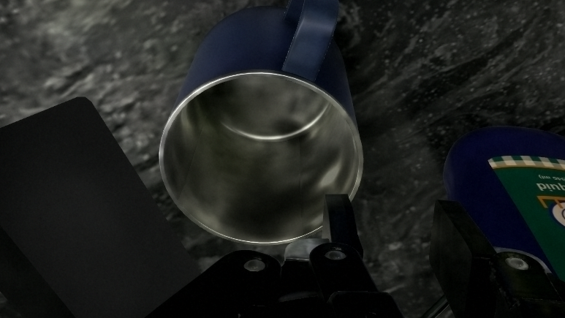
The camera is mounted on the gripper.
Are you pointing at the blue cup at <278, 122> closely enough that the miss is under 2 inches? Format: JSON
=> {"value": true}
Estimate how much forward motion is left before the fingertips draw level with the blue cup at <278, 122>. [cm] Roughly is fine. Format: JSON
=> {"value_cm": 16}
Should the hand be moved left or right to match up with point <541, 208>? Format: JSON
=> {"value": "right"}
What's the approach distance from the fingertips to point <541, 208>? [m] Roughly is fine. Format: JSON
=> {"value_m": 0.08}
